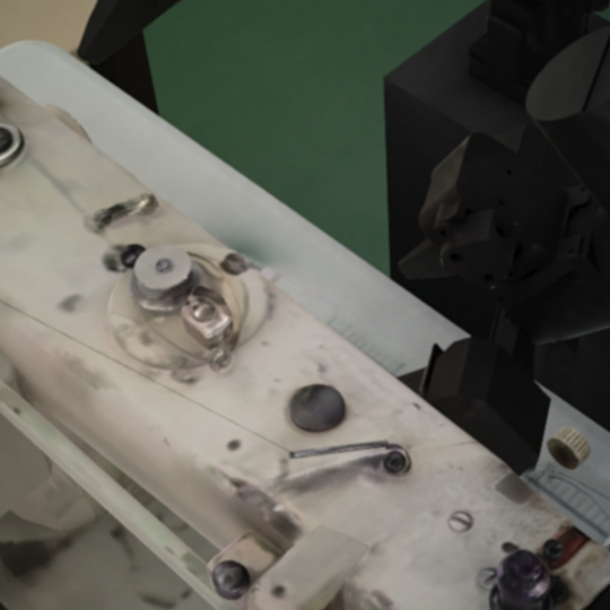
Question: Now find how far the surface at column 325, row 8 is from the surface at column 288, row 287. In centimetres, please.
Answer: 134.1

Question: Can you tell how far the surface at column 325, row 8 is from the camera in centimetres?
Answer: 213.4

Question: The surface at column 480, row 237 — depth in centimetres?
Answer: 63.9

Question: What's the depth of the surface at column 538, row 426 in this frame in centimetres?
Answer: 67.7

